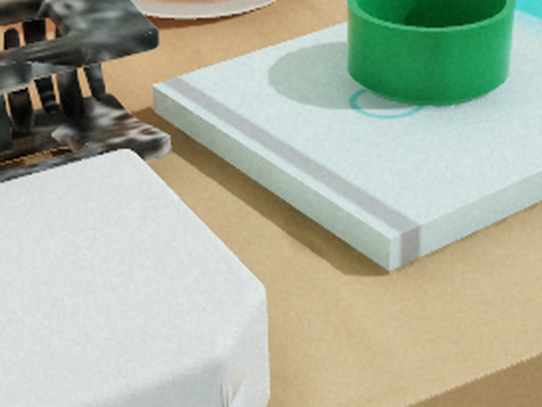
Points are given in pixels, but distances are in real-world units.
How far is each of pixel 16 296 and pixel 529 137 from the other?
9.5 cm

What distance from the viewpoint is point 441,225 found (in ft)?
0.540

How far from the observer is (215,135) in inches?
7.52

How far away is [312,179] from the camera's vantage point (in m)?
0.173

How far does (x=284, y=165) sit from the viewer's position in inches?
6.98

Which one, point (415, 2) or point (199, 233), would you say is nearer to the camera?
point (199, 233)

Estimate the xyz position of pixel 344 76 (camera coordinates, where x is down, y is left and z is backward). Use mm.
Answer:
(-24, -14, -205)

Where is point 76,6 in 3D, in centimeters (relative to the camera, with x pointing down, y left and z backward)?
(-3.4, 3.3, -18.0)

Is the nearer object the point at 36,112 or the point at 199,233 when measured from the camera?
the point at 199,233

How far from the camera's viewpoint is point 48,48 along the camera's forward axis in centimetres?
16.8

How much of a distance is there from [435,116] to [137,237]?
2.88 inches

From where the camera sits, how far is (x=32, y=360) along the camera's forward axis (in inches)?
4.63

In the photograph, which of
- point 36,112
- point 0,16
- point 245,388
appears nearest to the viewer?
point 245,388

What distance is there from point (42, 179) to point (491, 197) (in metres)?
0.069

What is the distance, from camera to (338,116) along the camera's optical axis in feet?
0.629

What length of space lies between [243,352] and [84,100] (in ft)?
0.308

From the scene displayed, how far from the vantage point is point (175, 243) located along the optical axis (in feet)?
0.447
